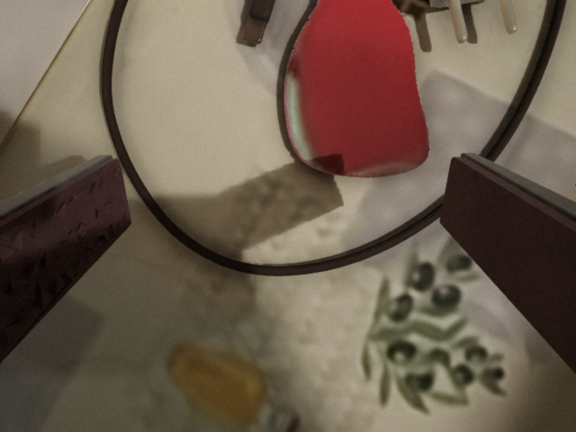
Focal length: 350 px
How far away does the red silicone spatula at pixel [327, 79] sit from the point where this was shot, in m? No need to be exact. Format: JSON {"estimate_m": 0.14}
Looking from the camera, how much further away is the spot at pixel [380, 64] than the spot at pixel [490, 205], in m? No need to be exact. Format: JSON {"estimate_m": 0.06}
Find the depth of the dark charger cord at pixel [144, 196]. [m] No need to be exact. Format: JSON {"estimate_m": 0.14}
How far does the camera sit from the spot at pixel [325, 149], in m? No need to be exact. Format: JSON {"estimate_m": 0.14}
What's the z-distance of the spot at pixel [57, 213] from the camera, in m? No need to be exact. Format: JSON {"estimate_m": 0.07}
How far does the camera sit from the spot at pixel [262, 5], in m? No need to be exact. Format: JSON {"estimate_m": 0.14}
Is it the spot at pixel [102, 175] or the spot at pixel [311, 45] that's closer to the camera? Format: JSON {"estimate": "spot at pixel [102, 175]"}
